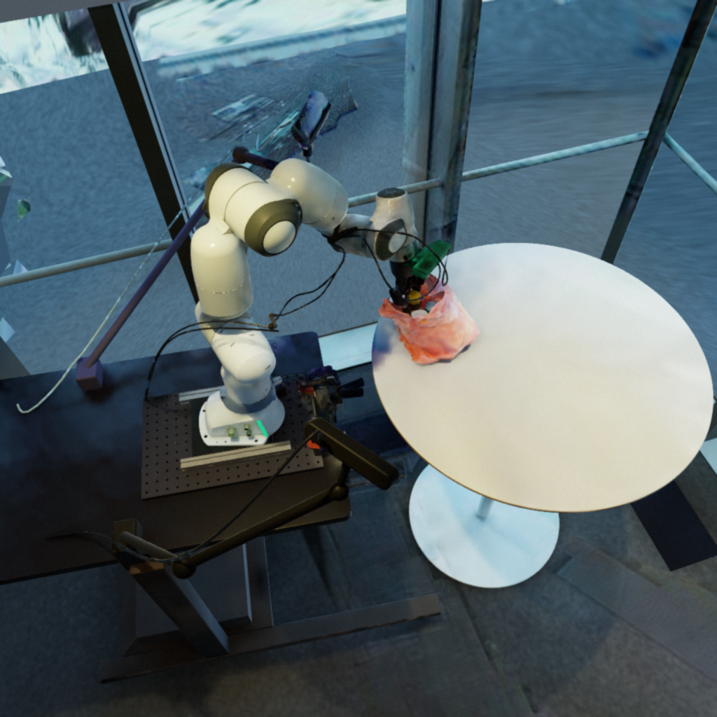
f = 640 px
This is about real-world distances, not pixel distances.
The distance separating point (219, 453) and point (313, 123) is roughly 3 feet.
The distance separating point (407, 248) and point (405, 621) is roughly 5 feet.
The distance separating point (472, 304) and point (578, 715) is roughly 5 feet.
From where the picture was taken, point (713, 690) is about 7 feet away.
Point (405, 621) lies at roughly 7 feet from the camera.
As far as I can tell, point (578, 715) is 7 feet from the camera.
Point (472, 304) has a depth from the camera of 6 feet.
